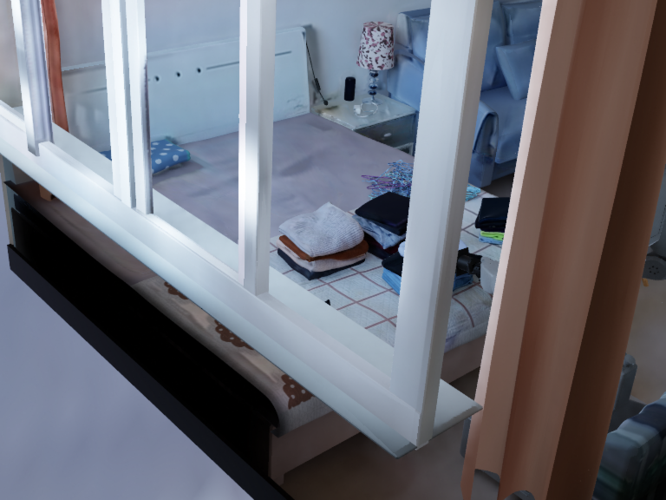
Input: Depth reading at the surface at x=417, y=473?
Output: Close to 3.48 metres.
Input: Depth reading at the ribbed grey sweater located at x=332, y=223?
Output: Close to 3.75 metres.
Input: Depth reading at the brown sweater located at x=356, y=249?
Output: Close to 3.78 metres.
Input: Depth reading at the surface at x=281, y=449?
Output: Close to 3.21 metres.
